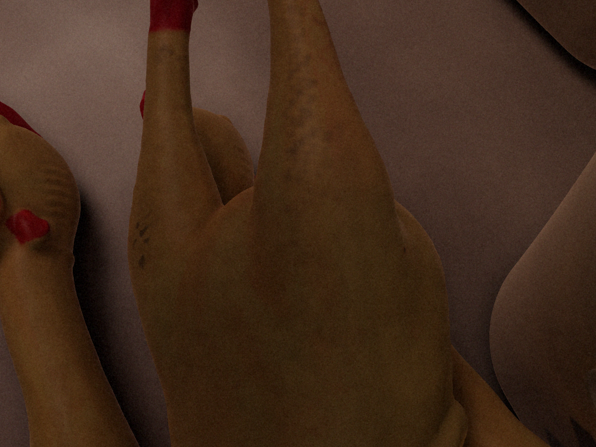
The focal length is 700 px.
What's the distance from my viewpoint to the yellow rubber chicken at column 353, row 267? Use a full sentence.
From the lens, the yellow rubber chicken at column 353, row 267 is about 14.9 cm away.
What's the distance from my viewpoint to the surface at column 340, row 387? Use a full sentence.
From the lens, the surface at column 340, row 387 is about 14.9 cm away.
What's the distance from my viewpoint to the surface at column 398, row 92? Use a full sentence.
From the lens, the surface at column 398, row 92 is about 30.1 cm away.
What's the distance from my viewpoint to the surface at column 540, row 239? Use a full sentence.
From the lens, the surface at column 540, row 239 is about 20.1 cm away.
